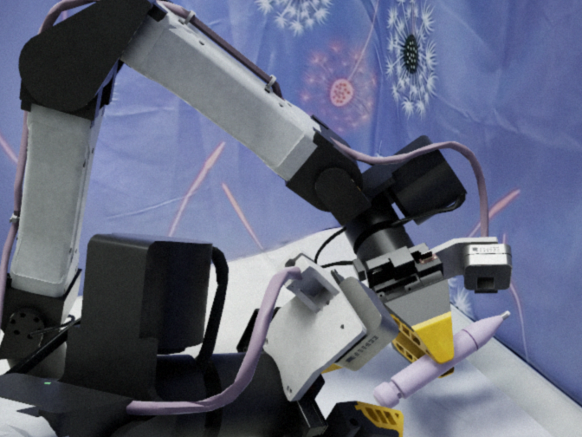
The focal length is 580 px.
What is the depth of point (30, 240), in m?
0.567
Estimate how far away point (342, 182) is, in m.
0.542
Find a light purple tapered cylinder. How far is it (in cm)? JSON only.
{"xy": [469, 341], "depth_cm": 49.6}
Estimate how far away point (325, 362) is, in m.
0.332
